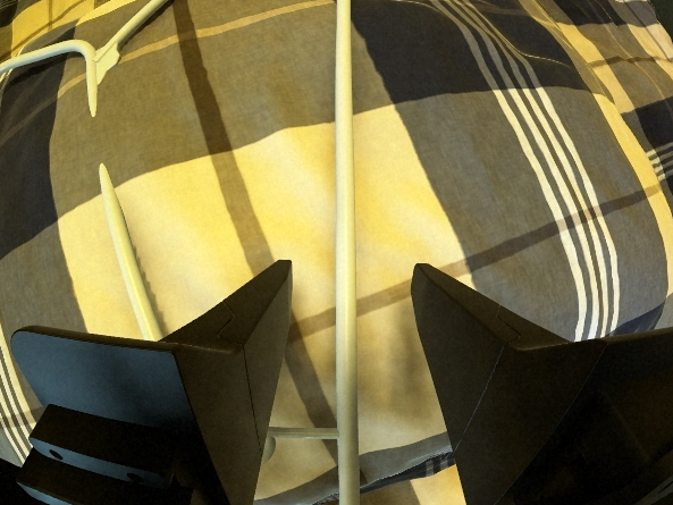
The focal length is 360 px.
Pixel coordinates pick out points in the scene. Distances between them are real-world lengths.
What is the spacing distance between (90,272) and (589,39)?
60.0 cm

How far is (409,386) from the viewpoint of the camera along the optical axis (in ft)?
0.449

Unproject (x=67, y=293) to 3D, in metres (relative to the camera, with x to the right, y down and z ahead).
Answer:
(-0.109, 0.016, 0.116)

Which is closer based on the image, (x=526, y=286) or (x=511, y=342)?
(x=511, y=342)

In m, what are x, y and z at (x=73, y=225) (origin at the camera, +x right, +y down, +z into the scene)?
(-0.107, -0.011, 0.118)

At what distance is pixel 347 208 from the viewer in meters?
0.124

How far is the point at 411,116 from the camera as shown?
146 mm

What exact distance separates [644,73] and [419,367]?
0.551 meters

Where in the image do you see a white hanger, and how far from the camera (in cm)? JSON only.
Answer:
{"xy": [347, 502], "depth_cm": 10.1}

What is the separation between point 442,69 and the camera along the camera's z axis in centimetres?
15.1

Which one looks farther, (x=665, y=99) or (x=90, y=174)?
(x=665, y=99)

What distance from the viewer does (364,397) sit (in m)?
0.133

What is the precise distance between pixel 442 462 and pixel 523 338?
7.44 inches

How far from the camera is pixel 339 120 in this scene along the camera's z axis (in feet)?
0.437

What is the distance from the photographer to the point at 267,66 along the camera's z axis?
144mm

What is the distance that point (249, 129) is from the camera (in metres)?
0.137

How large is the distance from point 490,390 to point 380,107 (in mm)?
123
